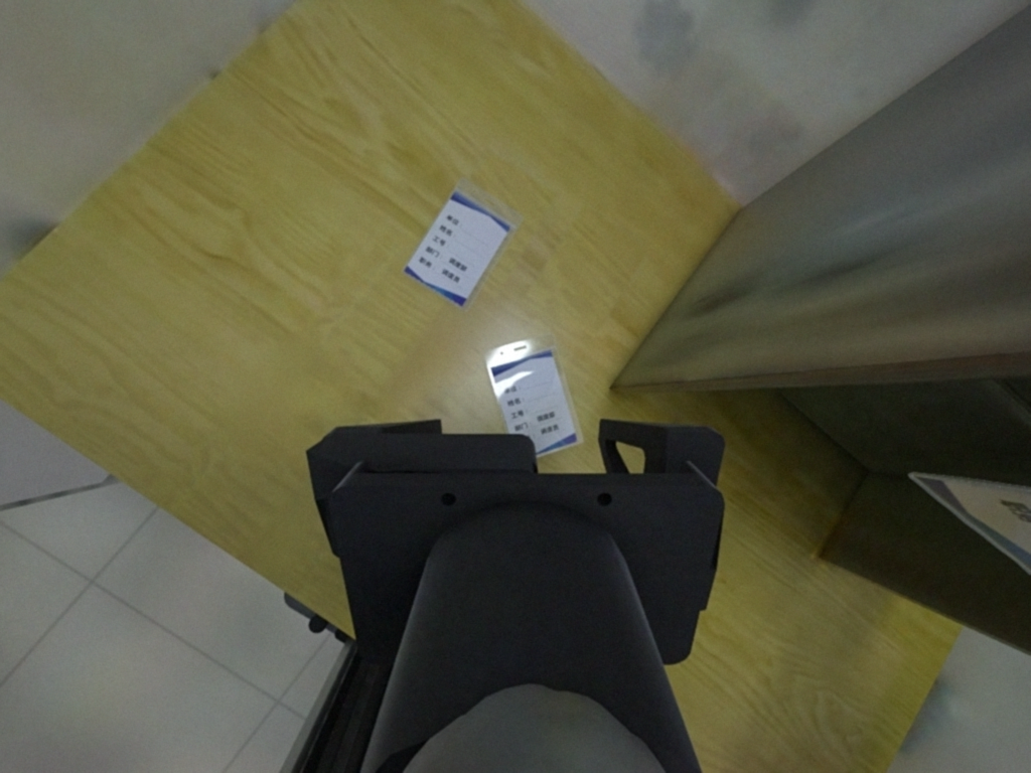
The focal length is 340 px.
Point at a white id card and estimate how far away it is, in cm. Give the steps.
Position in the image: (544, 400)
Edge pixels: (517, 342), (550, 452)
Size in pixels = √((550 − 517)² + (452 − 342)²) = 115 px
True size ≈ 11.8 cm
Depth = focal length × true size ÷ size in pixels = 340 × 11.8 ÷ 115 = 34.9 cm
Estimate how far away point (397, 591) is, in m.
0.10
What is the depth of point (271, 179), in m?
0.32
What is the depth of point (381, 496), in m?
0.09
